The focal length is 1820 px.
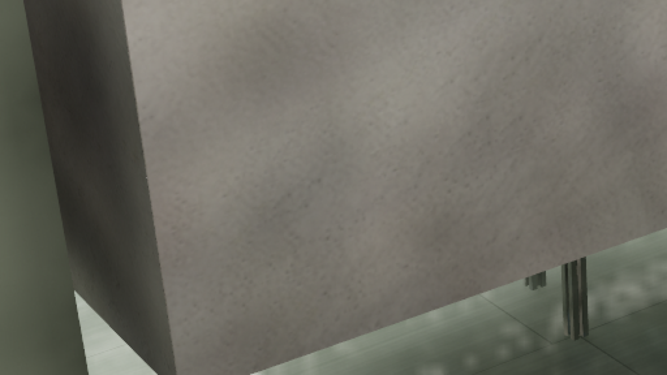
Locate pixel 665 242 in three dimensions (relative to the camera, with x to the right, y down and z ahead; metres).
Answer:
(0.788, 0.132, 4.314)

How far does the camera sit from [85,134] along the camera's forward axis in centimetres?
258.1

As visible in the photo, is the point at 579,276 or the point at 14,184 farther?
the point at 579,276

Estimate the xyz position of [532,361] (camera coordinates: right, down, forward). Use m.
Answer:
(0.424, 0.371, 3.876)

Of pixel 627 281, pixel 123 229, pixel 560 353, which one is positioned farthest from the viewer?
pixel 627 281

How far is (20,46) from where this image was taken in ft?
7.332

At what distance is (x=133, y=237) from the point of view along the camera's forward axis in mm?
2518

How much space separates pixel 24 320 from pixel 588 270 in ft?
6.931

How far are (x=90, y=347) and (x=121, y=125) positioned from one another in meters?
1.770

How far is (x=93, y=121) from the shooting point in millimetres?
2532

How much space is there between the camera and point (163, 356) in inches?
100.39

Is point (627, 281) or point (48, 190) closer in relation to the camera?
point (48, 190)

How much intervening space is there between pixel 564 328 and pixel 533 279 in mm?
220

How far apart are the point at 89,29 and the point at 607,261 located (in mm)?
2102

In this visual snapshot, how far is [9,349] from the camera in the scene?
7.764ft

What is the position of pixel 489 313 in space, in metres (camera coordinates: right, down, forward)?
(0.350, 0.283, 4.085)

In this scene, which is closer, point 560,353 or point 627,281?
point 560,353

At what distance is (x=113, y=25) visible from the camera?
234.0 cm

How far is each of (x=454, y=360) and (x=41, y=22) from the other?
158.6 cm

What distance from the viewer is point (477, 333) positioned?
13.139ft

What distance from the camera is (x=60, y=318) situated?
238.9 cm

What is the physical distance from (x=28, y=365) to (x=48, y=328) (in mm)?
56

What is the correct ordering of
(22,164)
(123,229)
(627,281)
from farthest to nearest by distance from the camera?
(627,281) > (123,229) > (22,164)
